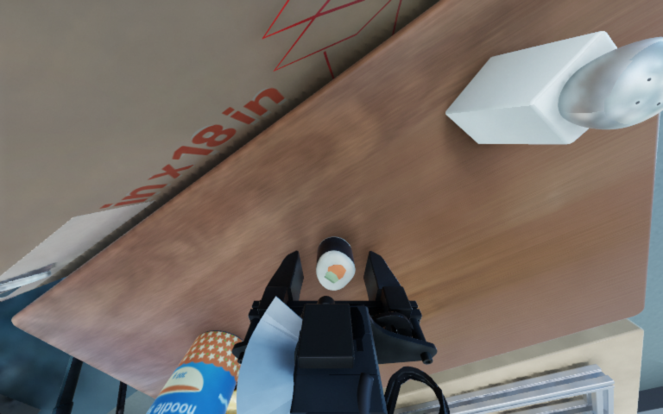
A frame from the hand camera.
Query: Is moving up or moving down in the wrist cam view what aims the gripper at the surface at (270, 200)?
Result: Up
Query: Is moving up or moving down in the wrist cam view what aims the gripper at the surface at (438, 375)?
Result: Down
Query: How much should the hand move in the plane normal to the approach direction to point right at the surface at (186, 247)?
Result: 131 millimeters to the left; 1 millimeter up
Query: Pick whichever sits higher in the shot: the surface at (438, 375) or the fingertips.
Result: The fingertips
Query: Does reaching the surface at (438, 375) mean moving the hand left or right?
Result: Right
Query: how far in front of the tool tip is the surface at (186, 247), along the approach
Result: 17 millimeters
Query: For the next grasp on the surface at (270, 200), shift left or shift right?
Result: Left
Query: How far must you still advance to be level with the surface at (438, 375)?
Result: 39 millimeters
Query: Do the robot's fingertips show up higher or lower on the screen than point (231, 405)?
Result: Higher
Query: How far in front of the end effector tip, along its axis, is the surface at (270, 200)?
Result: 18 millimeters
